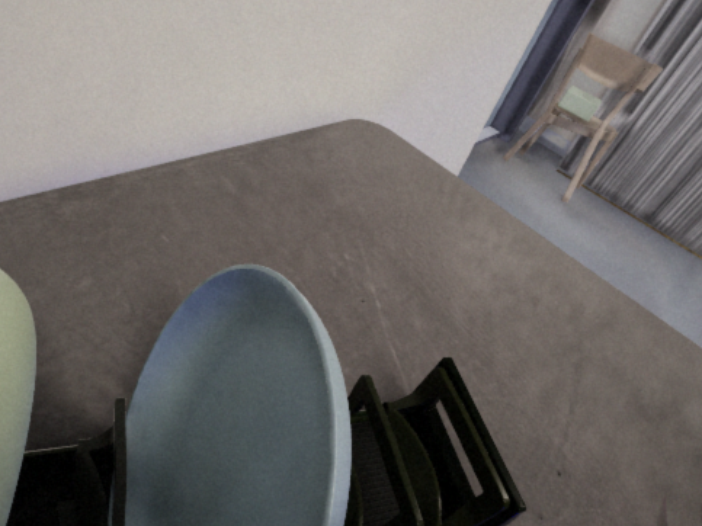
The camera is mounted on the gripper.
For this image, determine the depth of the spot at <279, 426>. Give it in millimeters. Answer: That's 222 millimeters.
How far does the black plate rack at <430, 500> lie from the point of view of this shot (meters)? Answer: 0.318 meters.
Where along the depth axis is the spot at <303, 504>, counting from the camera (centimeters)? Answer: The camera is 19.5 centimeters from the spot at <303, 504>.
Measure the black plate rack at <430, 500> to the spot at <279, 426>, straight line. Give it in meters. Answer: About 0.159 meters.
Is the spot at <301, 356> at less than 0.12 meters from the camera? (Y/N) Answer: N
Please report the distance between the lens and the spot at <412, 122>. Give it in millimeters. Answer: 983 millimeters.
